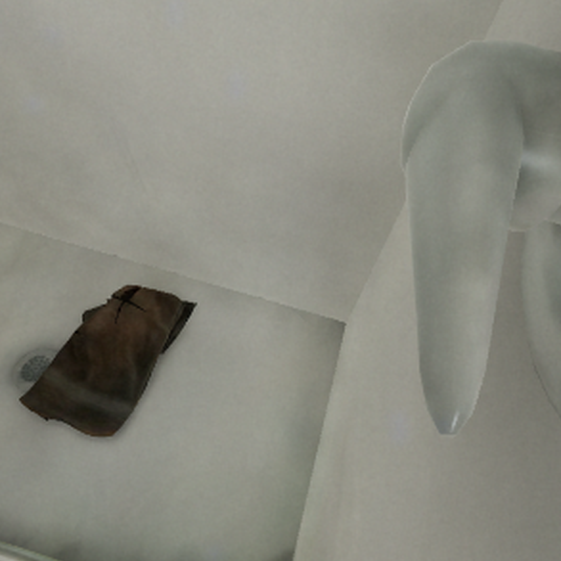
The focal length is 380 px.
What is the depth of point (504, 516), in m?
0.160
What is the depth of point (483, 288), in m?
0.069
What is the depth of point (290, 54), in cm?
50.6
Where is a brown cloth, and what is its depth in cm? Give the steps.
Position in the image: (133, 324)
Edges: (76, 329), (147, 381)
Apparent span = √((147 − 76)² + (381 − 329)²) = 88 px
Actual span ≈ 22.8 cm
Distance from the camera = focal length × actual span / apparent span = 380 × 22.8 / 88 = 98.5 cm
